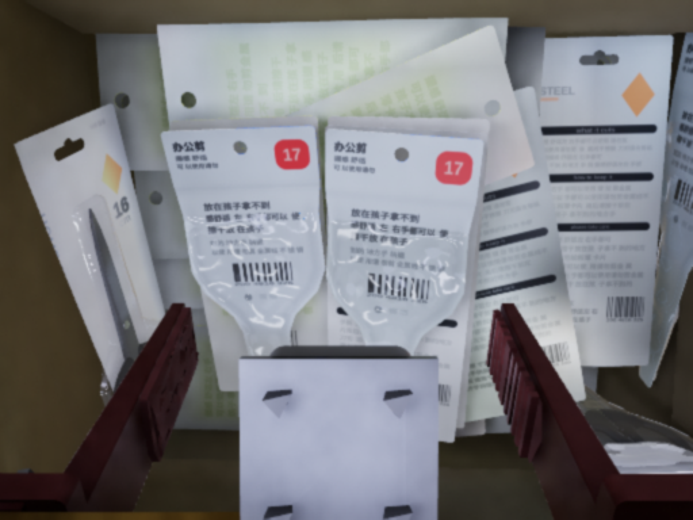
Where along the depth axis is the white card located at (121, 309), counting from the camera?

Its depth is about 13.2 in.

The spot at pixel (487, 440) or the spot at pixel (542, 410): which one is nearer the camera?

the spot at pixel (542, 410)

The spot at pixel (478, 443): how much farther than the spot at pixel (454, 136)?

Depth difference is 4.9 in.

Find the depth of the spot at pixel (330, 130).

Depth: 12.1 in.

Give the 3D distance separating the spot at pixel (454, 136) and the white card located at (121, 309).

~8.5 in

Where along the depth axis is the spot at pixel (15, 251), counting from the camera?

I'd estimate 10.1 in.

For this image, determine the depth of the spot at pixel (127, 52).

Its depth is about 13.2 in.

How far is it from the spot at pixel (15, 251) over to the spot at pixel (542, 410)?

~9.2 in

